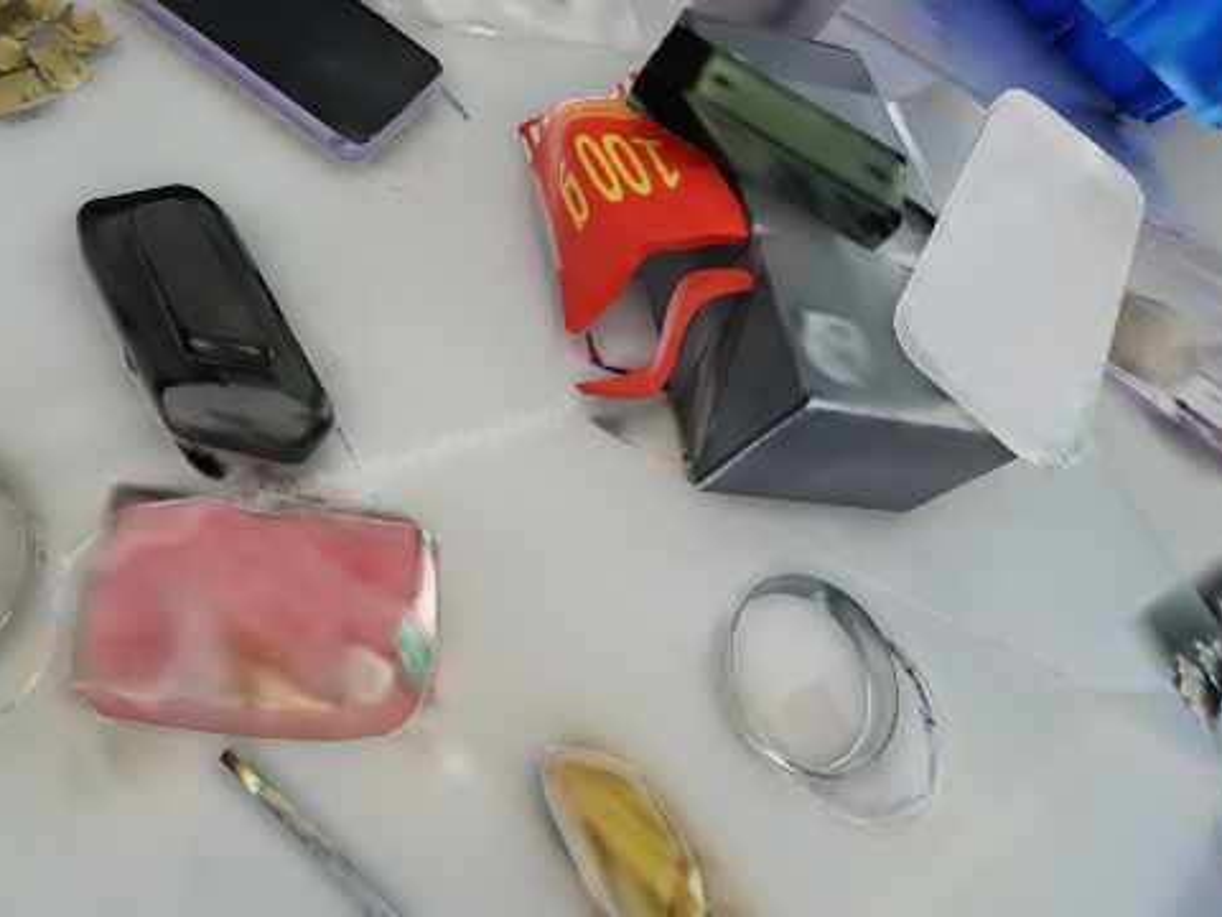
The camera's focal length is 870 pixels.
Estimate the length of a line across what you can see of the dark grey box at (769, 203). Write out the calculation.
Actual span ~ 22.3 cm
Edges: (707, 12), (869, 509)
Span in pixels = sqrt((869 - 707)**2 + (509 - 12)**2) = 523 px
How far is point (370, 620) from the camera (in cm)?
28.9
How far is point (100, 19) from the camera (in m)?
0.360
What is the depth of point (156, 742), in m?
0.261
